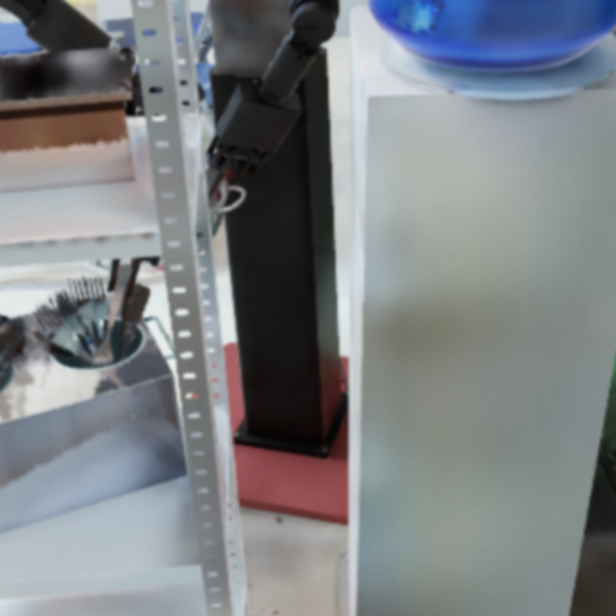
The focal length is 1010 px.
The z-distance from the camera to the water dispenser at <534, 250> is 1.09 meters.
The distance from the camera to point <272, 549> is 1.76 meters.
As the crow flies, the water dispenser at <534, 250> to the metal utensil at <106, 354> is 0.52 meters.
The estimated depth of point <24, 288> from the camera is 2.56 meters.
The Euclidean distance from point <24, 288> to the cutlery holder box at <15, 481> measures 1.44 meters.
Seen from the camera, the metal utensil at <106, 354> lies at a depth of 1.23 meters.
